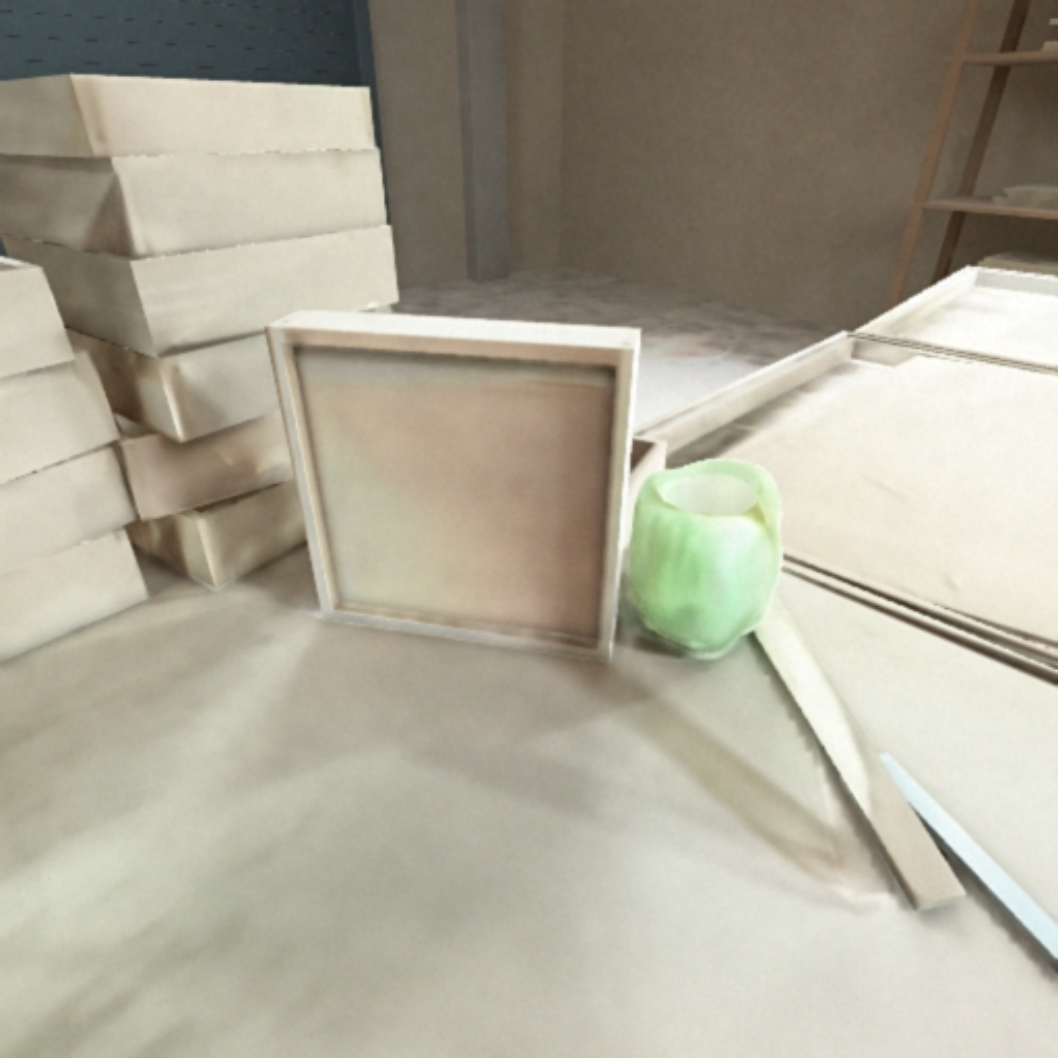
> In the real world, how wide is the green cup in millimeters? Digits only.
96
> Let's figure out how wide the wooden box at <439, 451> is. Report lengths in millimeters. Digits only.
202
> Distance of the pale blue strip from the lens in millimeters? Digits only.
313
> Distance, the green cup at <707, 542> to the flat wooden stick at <813, 685> in millimeters? Digits only.
110
> What's the 3D distance the pale blue strip at <970, 860> to the wooden box at <439, 451> in millimeters? Digits only.
336
